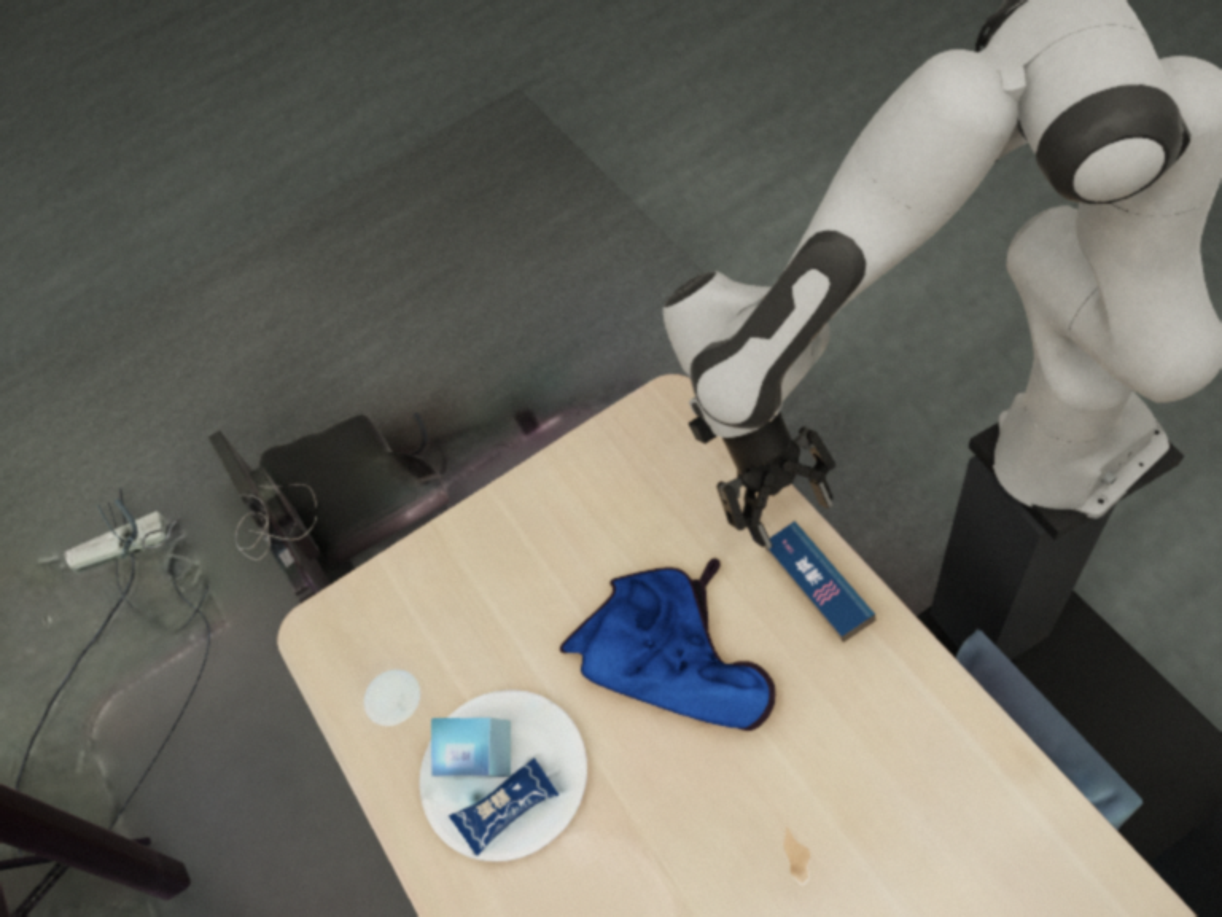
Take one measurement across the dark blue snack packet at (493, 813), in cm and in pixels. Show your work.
Actual size ~ 12.0 cm
Opposite edges: (462, 835), (547, 776)
Size in pixels = sqrt((547 - 462)**2 + (835 - 776)**2) = 103 px
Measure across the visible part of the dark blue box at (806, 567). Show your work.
Actual size ~ 16.4 cm
Opposite edges: (777, 533), (861, 630)
Size in pixels = sqrt((861 - 777)**2 + (630 - 533)**2) = 128 px
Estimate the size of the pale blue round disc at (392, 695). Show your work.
Actual size ~ 7.3 cm
Opposite edges: (392, 670), (392, 725)
Size in pixels = 725 - 670 = 55 px
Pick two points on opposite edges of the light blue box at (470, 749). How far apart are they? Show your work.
Actual size ~ 6.8 cm
Opposite edges: (470, 718), (470, 778)
Size in pixels = 778 - 718 = 60 px
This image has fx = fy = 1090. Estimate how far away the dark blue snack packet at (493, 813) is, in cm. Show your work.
Distance from the camera = focal length * actual size / size in pixels = 1090 * 12.0 / 103 = 127.0 cm
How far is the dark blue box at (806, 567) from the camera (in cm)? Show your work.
Distance from the camera = focal length * actual size / size in pixels = 1090 * 16.4 / 128 = 139.7 cm
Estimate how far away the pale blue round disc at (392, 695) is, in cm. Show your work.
Distance from the camera = focal length * actual size / size in pixels = 1090 * 7.3 / 55 = 144.7 cm
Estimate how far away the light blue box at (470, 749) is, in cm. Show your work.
Distance from the camera = focal length * actual size / size in pixels = 1090 * 6.8 / 60 = 123.5 cm
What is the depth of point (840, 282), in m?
0.98
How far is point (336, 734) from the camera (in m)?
1.39
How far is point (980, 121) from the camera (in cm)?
87.3
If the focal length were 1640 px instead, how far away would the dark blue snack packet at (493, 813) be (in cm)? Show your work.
Distance from the camera = focal length * actual size / size in pixels = 1640 * 12.0 / 103 = 191.1 cm
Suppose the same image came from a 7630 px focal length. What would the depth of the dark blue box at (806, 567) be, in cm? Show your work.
Distance from the camera = focal length * actual size / size in pixels = 7630 * 16.4 / 128 = 977.6 cm
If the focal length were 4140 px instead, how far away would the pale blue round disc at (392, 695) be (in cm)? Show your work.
Distance from the camera = focal length * actual size / size in pixels = 4140 * 7.3 / 55 = 549.5 cm
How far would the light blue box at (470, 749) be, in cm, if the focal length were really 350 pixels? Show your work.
Distance from the camera = focal length * actual size / size in pixels = 350 * 6.8 / 60 = 39.7 cm
